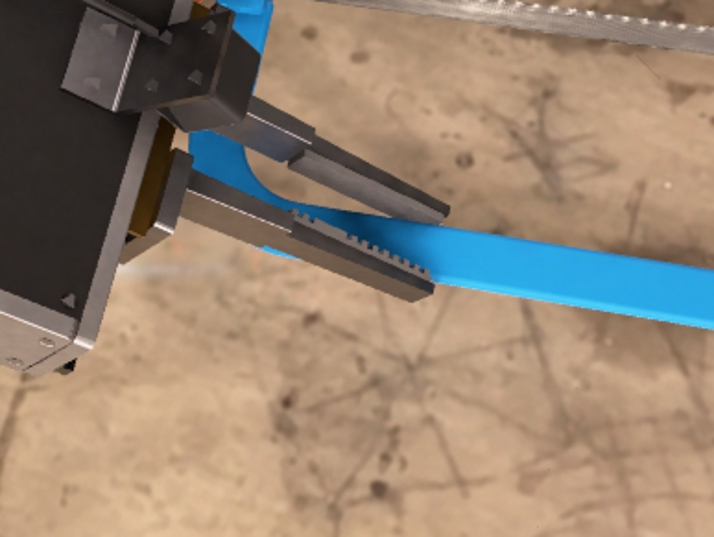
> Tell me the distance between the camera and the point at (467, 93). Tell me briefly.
Close to 56.4 cm.
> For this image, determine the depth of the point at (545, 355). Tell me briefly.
Close to 52.6 cm.
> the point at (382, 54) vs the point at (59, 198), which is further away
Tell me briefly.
The point at (382, 54) is deeper.
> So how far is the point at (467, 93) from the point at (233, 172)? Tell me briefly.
I get 10.4 cm.
